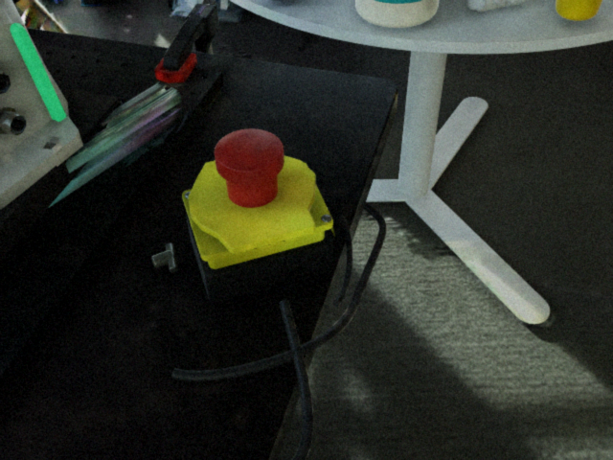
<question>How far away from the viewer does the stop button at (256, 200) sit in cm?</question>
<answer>37.7 centimeters</answer>
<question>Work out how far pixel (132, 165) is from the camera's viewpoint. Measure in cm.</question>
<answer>47.8 centimeters</answer>
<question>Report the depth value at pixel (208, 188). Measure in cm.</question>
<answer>39.3 centimeters</answer>
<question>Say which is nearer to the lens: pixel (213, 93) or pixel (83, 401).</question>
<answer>pixel (83, 401)</answer>
